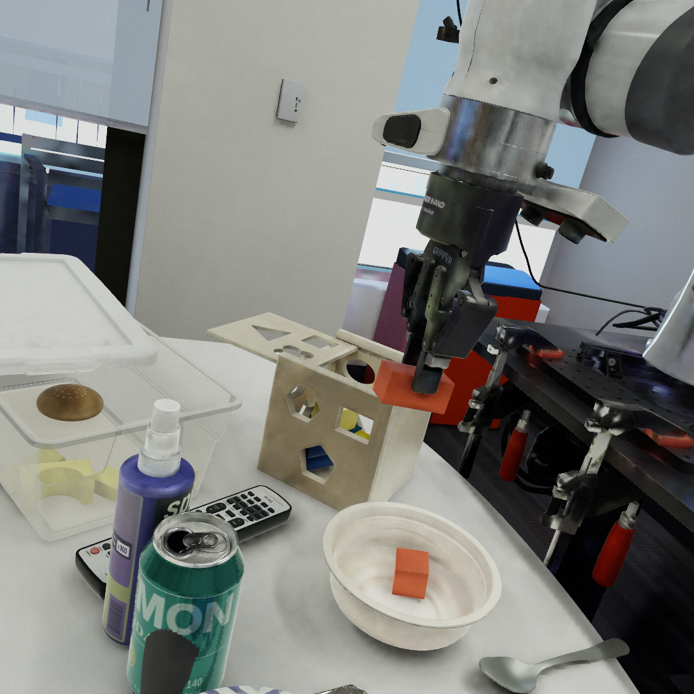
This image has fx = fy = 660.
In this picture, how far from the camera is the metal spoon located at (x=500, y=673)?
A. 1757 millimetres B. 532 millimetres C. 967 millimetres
B
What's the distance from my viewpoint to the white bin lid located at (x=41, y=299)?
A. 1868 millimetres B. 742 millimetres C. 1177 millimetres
B
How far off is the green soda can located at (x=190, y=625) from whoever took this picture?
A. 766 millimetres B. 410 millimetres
B
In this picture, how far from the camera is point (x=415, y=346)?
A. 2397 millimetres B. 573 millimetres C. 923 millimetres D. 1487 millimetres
B
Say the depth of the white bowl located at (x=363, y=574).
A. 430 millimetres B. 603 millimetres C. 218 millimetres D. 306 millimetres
B
